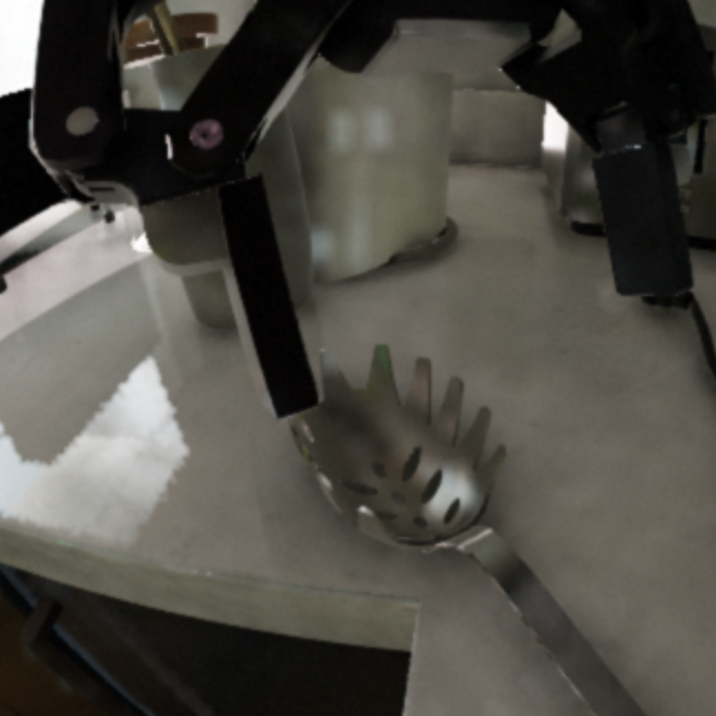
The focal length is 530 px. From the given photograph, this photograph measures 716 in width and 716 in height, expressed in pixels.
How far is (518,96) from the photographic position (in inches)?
23.78

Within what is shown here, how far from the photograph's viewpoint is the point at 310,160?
12.78 inches

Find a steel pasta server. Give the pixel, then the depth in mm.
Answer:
(339, 451), 198 mm

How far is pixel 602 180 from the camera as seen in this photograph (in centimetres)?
11.8

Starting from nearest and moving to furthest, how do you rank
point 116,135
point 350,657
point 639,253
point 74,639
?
point 116,135, point 639,253, point 350,657, point 74,639

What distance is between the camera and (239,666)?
0.241m

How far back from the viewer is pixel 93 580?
0.196 metres

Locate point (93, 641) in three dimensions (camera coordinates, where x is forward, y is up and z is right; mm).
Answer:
(282, -172, -183)

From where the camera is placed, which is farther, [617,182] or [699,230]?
[699,230]

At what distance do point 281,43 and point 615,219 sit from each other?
9.0cm

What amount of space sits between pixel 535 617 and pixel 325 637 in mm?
97

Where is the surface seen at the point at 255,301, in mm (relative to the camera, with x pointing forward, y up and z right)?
(77, 8, -15)

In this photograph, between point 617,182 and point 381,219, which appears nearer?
point 617,182

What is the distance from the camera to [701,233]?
1.195 ft

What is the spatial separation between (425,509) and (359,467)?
0.032 m

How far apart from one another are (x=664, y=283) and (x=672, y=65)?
0.214ft

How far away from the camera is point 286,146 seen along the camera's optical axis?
277 mm

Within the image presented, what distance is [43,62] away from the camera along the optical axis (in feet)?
0.201
